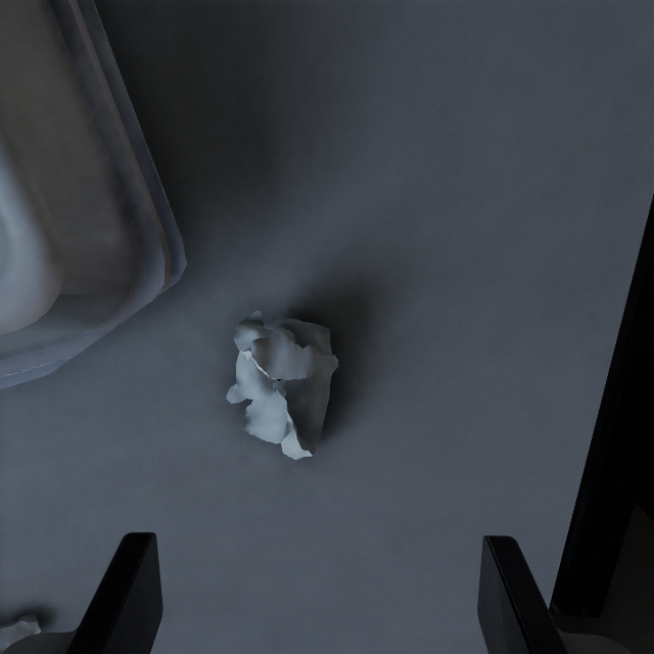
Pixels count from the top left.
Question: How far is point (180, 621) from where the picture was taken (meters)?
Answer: 0.28 meters

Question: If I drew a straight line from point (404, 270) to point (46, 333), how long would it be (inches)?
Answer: 5 inches

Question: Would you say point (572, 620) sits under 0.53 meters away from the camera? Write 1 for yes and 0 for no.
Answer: 0

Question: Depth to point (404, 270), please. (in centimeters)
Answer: 24 centimeters

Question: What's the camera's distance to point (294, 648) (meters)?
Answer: 0.29 meters

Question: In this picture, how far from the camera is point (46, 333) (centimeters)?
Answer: 19 centimeters

